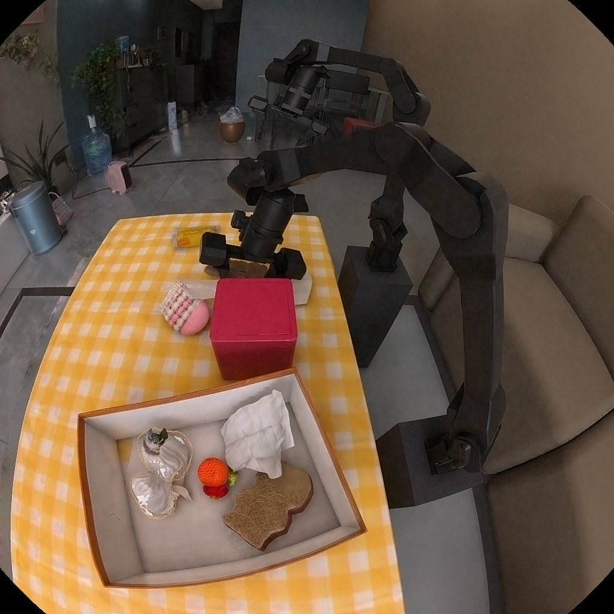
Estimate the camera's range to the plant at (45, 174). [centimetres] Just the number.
113
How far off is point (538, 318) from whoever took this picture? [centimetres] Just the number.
64
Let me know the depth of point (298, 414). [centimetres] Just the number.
37
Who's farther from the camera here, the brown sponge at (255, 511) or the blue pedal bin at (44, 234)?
blue pedal bin
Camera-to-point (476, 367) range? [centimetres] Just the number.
24
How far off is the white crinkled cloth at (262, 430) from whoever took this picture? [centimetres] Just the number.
32
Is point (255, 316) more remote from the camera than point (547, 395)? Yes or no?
no
